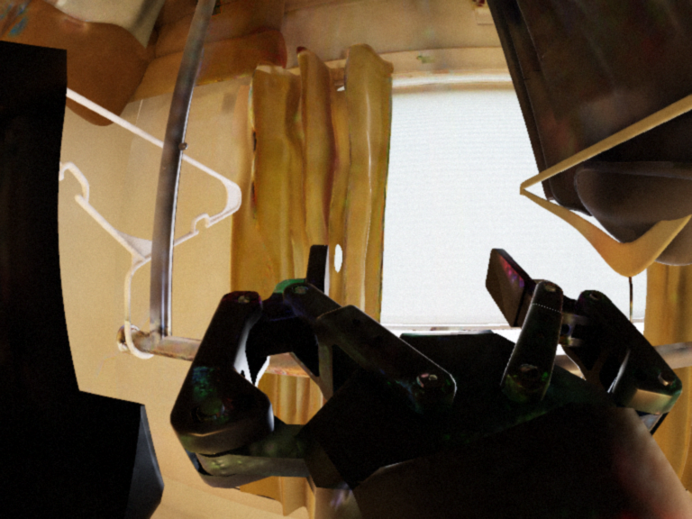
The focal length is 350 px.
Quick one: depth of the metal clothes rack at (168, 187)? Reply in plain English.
The metal clothes rack at (168, 187) sits about 32.6 cm away.
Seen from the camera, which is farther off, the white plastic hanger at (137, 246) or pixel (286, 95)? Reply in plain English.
Probably pixel (286, 95).
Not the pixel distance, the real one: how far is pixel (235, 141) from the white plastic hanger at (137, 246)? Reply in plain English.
That's roughly 107.4 cm.
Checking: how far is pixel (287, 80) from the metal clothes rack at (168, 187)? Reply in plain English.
Close to 111.4 cm.
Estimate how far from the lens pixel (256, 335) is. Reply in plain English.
Around 11.1 cm.
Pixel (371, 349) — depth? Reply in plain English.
8.3 cm.
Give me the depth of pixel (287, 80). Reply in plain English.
Roughly 124.8 cm.
